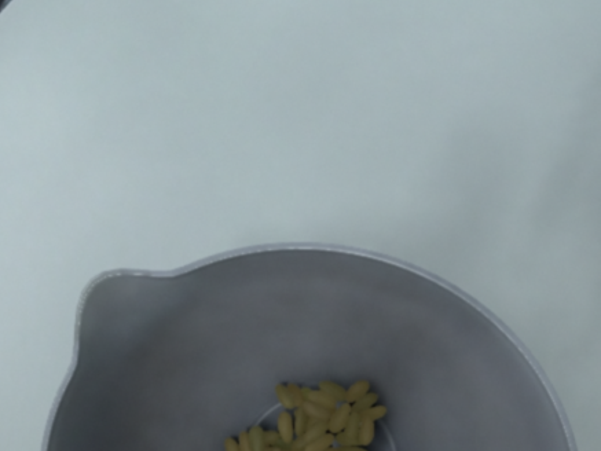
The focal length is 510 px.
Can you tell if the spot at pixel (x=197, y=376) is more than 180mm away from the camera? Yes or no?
yes
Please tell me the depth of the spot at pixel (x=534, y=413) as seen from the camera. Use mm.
173mm
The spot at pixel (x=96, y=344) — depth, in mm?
188mm
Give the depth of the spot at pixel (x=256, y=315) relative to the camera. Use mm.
249mm
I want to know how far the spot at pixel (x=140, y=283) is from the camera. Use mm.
189mm
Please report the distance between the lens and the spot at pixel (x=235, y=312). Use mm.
240mm
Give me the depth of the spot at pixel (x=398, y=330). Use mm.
243mm
